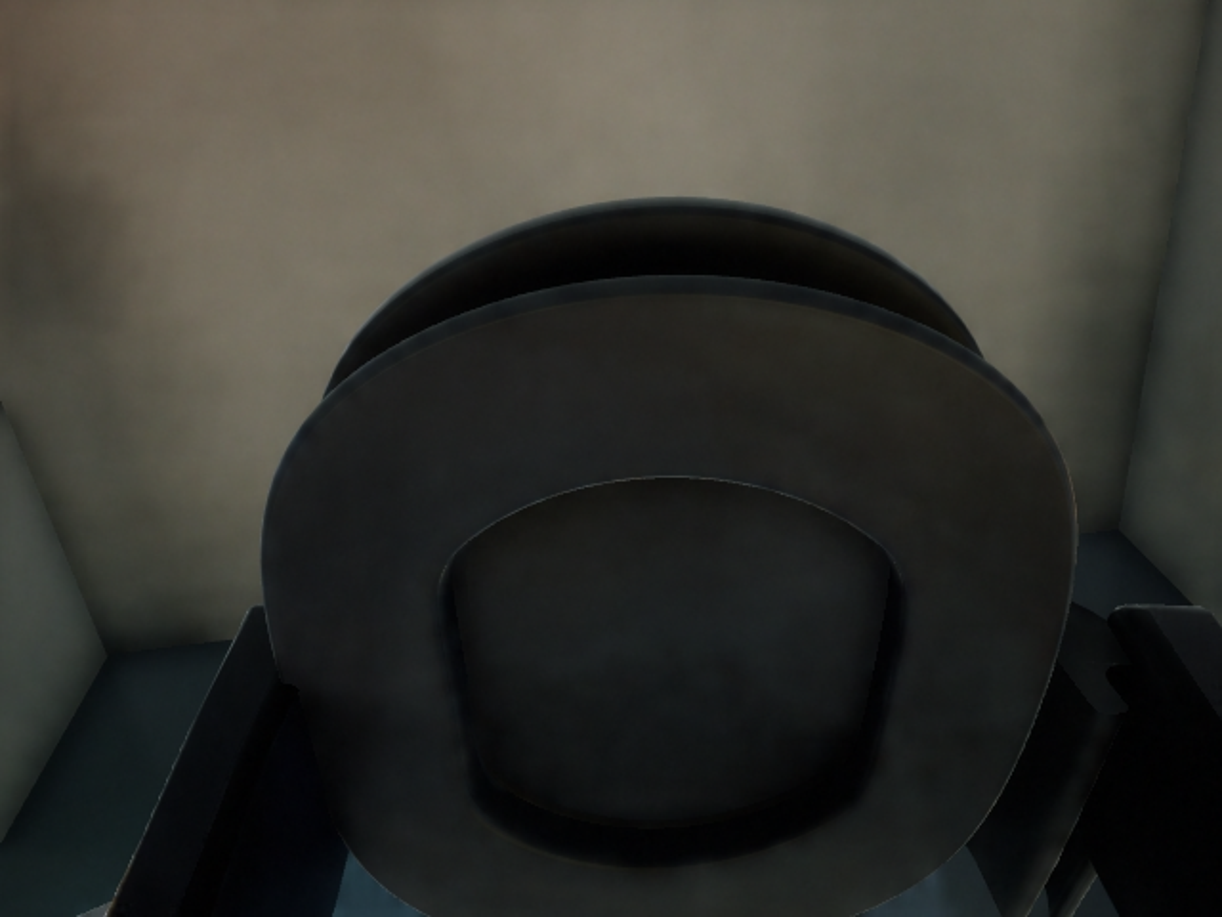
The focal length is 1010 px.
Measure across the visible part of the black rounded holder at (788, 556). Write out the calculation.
Real size ~ 5.1 cm
Endpoints: (259, 556), (1076, 556)
Size in the image = 1076 - 259 = 817 px
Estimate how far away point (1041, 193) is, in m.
0.203
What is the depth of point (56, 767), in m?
0.206
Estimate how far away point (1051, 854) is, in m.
0.082
